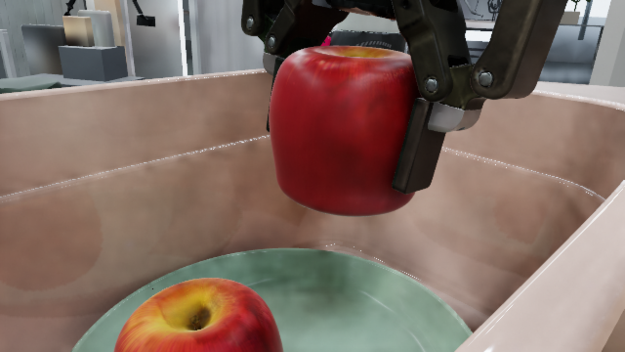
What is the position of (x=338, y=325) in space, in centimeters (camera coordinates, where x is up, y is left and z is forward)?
(-8.9, -1.5, 26.1)

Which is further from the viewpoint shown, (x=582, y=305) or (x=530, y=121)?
(x=530, y=121)

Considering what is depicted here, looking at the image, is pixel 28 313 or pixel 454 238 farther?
pixel 454 238

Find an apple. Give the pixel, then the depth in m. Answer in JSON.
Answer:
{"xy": [361, 138], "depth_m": 0.167}

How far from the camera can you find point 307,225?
35.0 cm

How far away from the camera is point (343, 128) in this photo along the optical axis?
16.7 centimetres

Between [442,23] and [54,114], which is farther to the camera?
[54,114]

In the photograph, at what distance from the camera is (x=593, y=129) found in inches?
9.03

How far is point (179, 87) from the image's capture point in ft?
0.83

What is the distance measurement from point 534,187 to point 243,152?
7.09 inches

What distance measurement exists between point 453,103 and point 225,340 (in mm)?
116

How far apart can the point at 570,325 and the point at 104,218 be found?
227mm

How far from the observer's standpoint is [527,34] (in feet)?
0.44

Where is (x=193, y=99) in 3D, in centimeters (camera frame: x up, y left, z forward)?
(4.6, 7.1, 26.1)

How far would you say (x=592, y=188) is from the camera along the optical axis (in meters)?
0.23

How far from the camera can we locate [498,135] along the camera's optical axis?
0.875 feet

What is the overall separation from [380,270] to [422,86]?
5.89 inches

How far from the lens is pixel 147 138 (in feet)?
0.81
